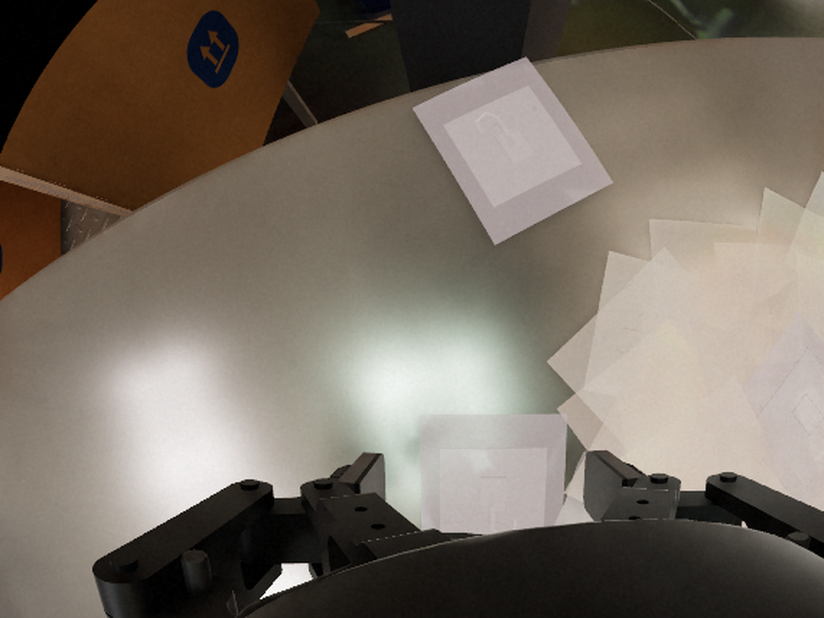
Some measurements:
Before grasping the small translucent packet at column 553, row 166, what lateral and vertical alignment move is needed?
1.0in right, 4.5in up

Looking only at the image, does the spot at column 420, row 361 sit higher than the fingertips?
yes

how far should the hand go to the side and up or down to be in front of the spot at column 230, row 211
4.2in left, 4.0in up

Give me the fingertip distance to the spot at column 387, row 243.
about 3.7in

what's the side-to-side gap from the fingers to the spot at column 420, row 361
0.9in left

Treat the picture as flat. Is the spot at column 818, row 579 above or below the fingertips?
below

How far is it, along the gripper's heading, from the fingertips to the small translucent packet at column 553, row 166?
about 0.3in

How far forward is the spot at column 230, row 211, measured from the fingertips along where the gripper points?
about 0.6in

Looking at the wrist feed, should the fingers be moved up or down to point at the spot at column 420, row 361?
up

